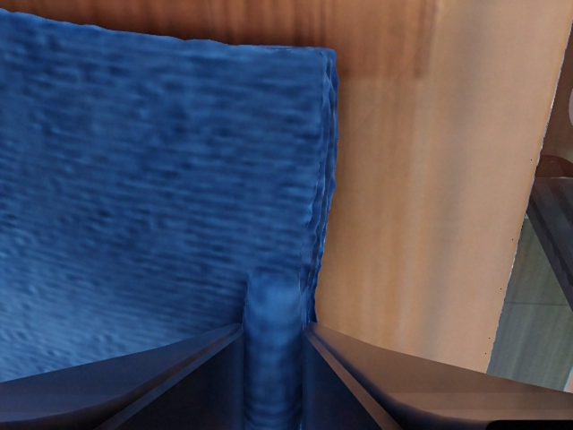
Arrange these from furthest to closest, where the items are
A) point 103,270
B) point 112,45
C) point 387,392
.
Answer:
point 103,270 > point 112,45 > point 387,392

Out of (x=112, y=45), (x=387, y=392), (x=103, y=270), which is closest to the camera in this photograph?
(x=387, y=392)

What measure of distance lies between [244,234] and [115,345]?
0.120 feet

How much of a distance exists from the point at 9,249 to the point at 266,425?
5.0cm

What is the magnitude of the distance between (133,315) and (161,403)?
0.059m

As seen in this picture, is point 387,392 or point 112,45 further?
point 112,45

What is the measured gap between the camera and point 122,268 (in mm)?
84

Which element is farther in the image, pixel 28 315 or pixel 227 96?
pixel 28 315

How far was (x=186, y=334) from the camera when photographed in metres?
0.090

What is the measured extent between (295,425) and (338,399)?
0.044 metres

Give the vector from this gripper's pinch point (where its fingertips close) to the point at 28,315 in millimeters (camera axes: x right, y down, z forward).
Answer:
(-44, -4, 3)

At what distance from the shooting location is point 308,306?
0.085 m

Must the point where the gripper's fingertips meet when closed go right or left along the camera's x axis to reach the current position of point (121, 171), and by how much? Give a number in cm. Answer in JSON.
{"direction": "left", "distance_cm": 2.1}

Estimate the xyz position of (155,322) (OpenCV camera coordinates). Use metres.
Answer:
(-0.022, 0.018, 0.090)

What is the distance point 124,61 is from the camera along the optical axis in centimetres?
6.5

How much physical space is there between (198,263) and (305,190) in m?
0.021

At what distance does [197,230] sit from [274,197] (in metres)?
0.013

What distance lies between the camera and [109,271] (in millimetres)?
84

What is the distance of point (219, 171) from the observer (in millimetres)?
72

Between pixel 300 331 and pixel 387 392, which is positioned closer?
pixel 387 392

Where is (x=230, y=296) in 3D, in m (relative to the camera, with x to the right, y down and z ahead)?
(-0.009, 0.013, 0.084)

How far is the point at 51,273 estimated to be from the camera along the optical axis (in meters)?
0.088

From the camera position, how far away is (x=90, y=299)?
0.292ft

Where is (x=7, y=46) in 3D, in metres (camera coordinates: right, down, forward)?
(-0.035, -0.021, 0.066)

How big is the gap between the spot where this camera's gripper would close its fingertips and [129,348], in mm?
26

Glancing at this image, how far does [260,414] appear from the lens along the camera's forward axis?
0.076 metres
